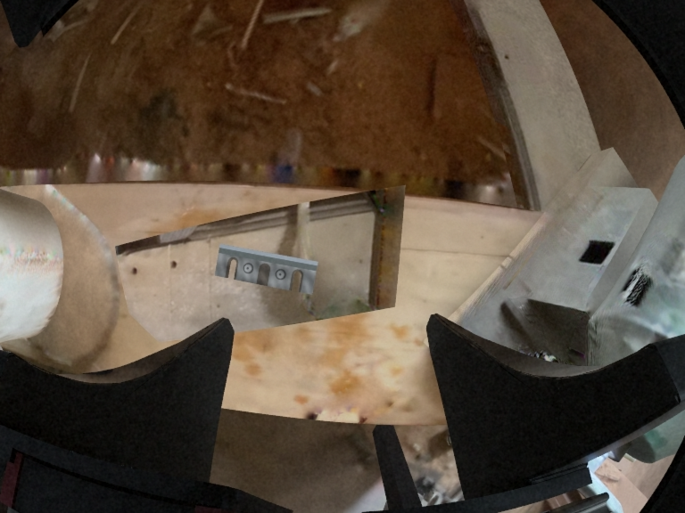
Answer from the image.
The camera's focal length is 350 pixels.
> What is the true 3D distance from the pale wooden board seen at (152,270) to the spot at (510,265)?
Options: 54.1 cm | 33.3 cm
33.3 cm
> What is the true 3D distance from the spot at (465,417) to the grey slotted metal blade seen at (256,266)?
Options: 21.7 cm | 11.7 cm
21.7 cm
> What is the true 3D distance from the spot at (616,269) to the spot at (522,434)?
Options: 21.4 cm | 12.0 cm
21.4 cm
